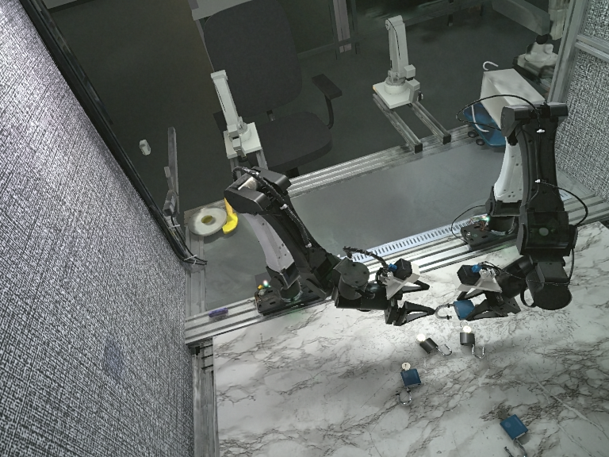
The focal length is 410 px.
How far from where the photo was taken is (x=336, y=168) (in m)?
1.53

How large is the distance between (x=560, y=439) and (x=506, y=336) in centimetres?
22.6

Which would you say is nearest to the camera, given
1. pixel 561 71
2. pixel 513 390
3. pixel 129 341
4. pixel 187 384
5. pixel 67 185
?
pixel 67 185

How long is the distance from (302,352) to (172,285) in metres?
0.42

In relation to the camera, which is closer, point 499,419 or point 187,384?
point 499,419

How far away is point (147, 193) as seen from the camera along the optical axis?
1090mm

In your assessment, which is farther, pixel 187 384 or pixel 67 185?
pixel 187 384

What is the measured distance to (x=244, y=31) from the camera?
212.1 cm

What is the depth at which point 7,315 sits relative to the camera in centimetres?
50.1

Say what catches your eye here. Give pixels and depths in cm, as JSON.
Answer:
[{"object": "blue padlock", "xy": [459, 307], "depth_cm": 90.2}, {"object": "white reel", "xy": [207, 224], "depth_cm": 140.2}]

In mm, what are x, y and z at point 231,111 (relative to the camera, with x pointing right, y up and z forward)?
(-273, 434, 1509)

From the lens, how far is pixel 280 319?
1111 millimetres

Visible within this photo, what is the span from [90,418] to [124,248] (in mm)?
395

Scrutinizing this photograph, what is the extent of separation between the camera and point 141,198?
1.09 meters

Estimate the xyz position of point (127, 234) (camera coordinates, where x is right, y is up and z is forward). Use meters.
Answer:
(-0.413, -0.014, 0.944)

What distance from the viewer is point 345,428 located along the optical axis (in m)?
0.88

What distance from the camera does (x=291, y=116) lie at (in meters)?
2.44

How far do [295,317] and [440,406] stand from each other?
413 millimetres
